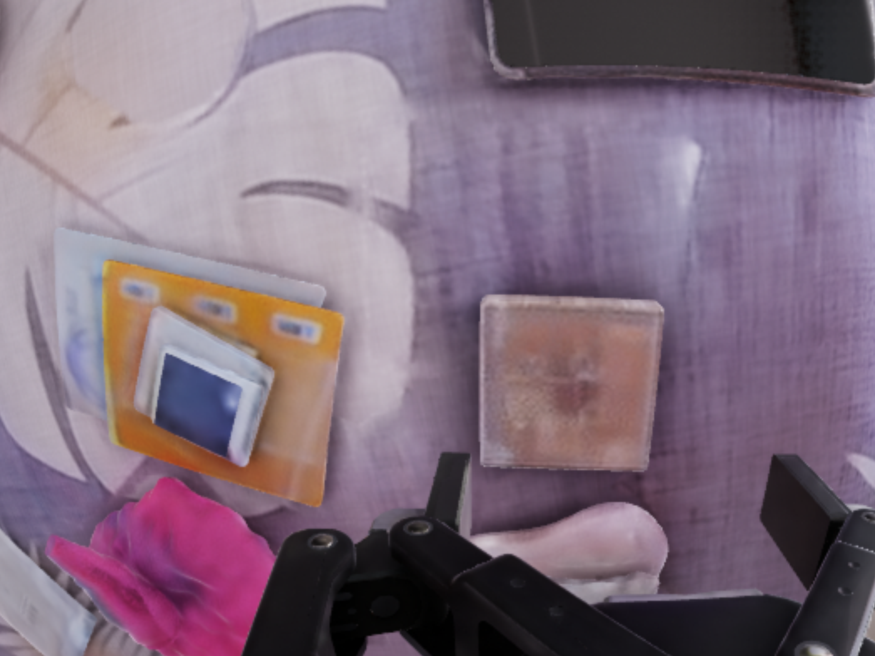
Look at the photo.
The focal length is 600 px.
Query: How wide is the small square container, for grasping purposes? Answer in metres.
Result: 0.067 metres.
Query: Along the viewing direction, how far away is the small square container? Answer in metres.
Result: 0.222 metres.
